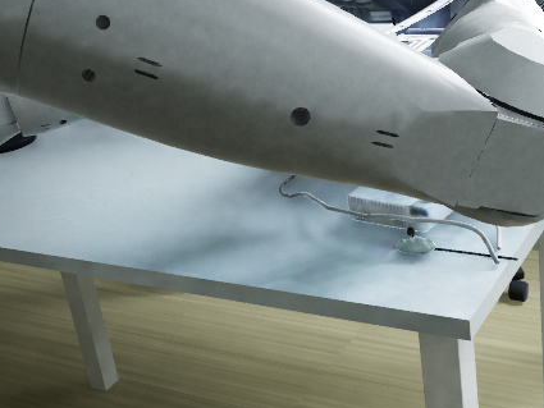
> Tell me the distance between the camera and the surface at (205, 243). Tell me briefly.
Estimated at 1186 mm.
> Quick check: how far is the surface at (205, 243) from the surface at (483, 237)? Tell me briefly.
Close to 351 mm.
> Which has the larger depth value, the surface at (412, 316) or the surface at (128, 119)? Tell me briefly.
The surface at (412, 316).
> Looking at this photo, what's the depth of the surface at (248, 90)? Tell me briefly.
About 498 mm from the camera.
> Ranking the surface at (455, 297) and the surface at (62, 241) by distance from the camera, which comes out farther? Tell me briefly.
The surface at (62, 241) lies farther out.
